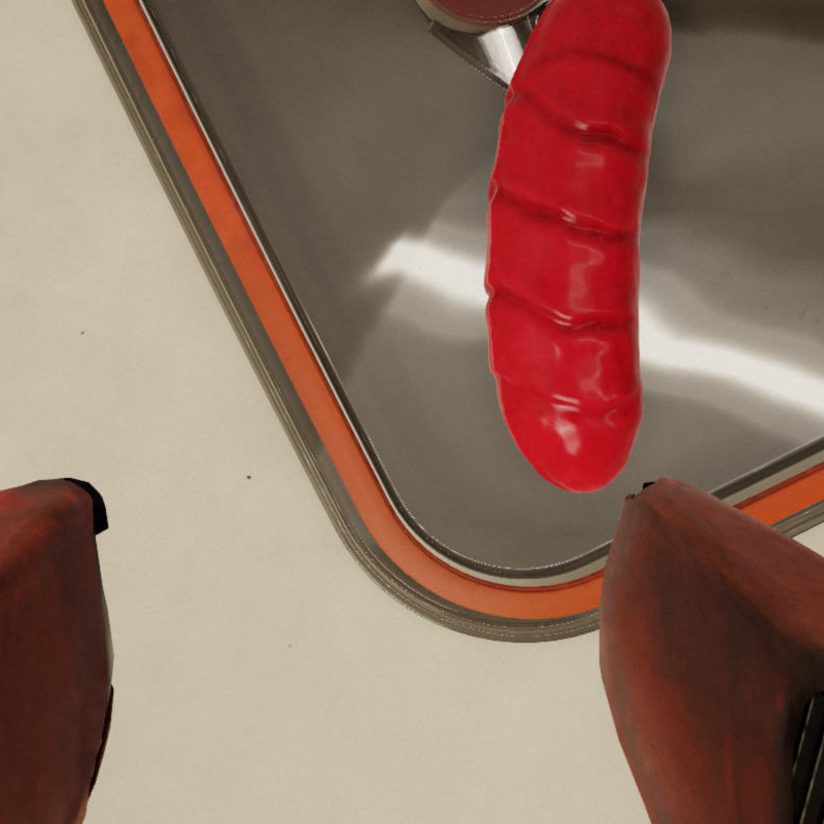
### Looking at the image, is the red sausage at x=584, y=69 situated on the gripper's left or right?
Right.

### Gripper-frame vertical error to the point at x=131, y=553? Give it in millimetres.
Down: 56 mm.

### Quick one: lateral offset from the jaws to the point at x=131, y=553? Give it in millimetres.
Left: 47 mm.

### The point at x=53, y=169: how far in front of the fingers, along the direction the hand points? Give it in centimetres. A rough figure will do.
13 cm.

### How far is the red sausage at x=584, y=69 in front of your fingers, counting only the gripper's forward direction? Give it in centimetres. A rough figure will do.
10 cm.

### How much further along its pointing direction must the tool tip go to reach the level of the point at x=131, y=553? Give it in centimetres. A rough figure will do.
10 cm.

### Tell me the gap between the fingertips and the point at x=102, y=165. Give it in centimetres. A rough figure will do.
14 cm.

